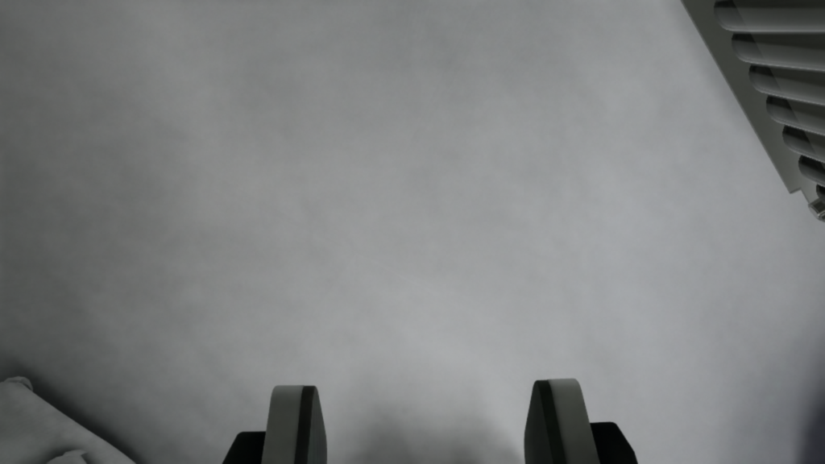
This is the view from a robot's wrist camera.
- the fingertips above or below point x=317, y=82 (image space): Below.
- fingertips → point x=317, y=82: 183 mm.
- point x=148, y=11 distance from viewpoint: 263 mm.
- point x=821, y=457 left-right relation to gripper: Right.
